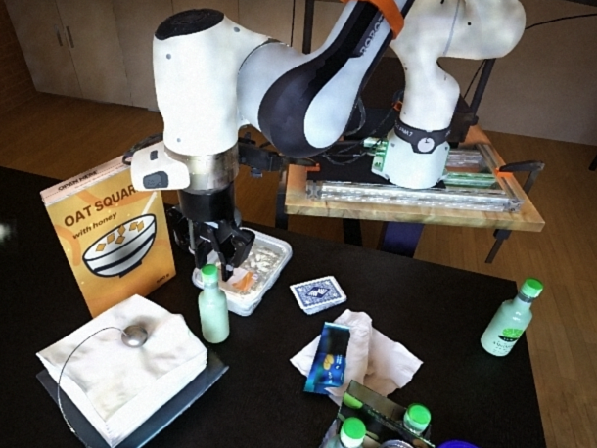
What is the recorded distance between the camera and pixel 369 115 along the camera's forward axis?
1177 mm

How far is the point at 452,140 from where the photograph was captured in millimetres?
1216

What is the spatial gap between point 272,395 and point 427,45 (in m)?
0.705

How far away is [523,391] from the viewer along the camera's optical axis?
0.677 meters

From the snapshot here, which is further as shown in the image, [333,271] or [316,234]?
[316,234]

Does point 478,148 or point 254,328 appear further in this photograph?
point 478,148

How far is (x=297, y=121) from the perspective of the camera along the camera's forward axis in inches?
15.74

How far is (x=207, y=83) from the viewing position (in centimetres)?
40.9

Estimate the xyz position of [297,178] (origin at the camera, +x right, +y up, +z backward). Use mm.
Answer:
(-6, 118, -1068)

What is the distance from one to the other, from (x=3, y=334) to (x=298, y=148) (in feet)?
2.120

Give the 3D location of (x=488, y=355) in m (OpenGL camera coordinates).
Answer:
(0.334, -0.233, -0.728)

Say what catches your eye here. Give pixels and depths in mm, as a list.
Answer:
- napkin (374,354): 708 mm
- dark square tray (78,420): 539 mm

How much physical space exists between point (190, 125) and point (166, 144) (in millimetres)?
48

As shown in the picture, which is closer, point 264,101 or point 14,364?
point 264,101

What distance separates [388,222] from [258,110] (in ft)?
2.203

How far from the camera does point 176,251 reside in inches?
34.66

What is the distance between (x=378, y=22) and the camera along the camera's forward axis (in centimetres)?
41.0

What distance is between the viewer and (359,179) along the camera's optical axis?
1.001 metres
